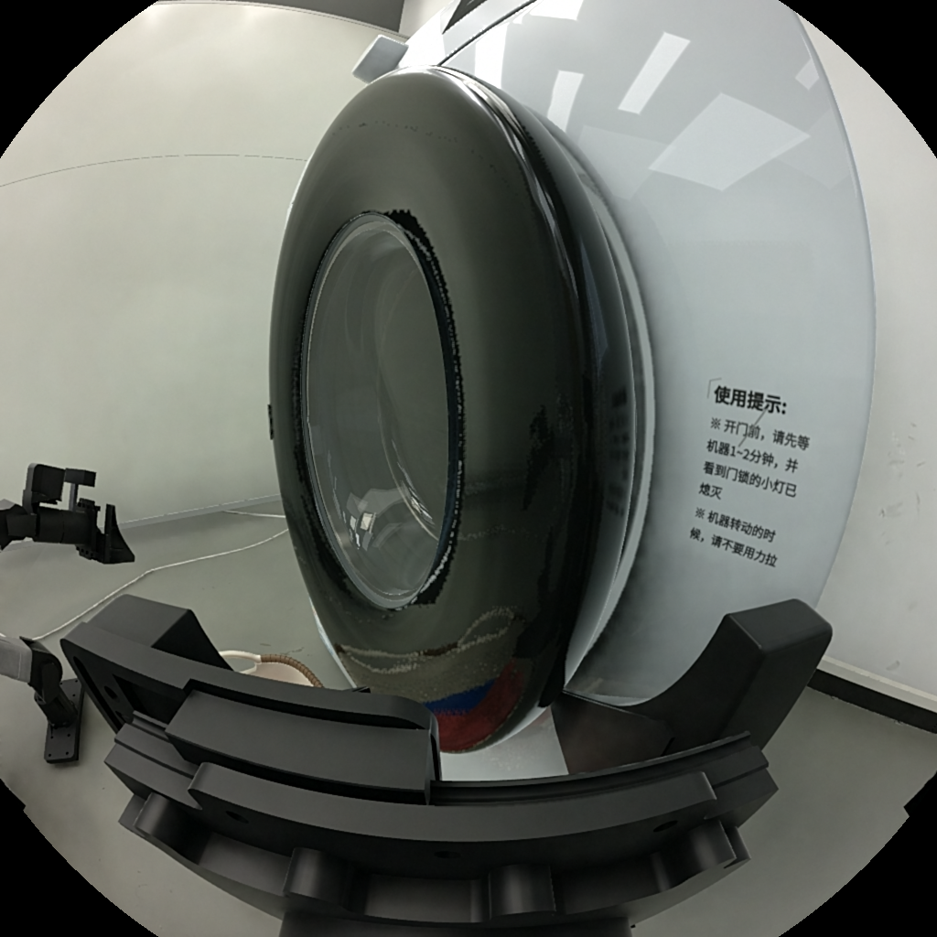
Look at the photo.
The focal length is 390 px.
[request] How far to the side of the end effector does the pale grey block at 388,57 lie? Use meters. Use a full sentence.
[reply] The lateral shift required before the jaws line up with the pale grey block at 388,57 is 0.063 m left.
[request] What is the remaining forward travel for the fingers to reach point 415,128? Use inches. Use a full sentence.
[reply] Ignoring sideways offset, point 415,128 is ahead of the fingertips along the tool axis by 1.8 in.
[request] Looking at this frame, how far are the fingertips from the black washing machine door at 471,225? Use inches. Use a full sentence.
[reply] The gap between the jaw tips and the black washing machine door at 471,225 is about 6.8 in.
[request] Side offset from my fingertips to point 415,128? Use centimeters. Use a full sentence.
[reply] The side offset from the fingertips to point 415,128 works out to 1.9 cm left.
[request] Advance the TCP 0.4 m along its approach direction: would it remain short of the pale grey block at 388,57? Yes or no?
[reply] No
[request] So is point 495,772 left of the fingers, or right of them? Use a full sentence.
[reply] With respect to the fingers, point 495,772 is located on the right.
